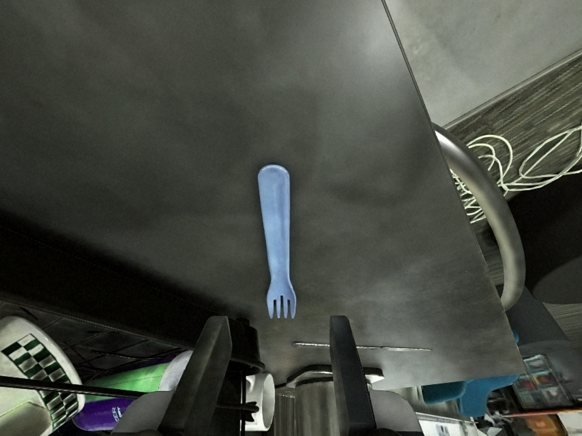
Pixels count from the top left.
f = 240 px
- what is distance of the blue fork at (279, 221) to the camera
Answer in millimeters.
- Estimated at 148 mm.
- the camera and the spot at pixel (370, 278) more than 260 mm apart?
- no
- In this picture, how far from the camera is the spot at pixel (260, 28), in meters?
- Estimated at 0.082 m.
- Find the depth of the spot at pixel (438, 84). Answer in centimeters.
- Its depth is about 87.3 cm.
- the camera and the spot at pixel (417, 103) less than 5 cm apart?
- no
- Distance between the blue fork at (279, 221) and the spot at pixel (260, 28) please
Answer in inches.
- Around 3.7 in.
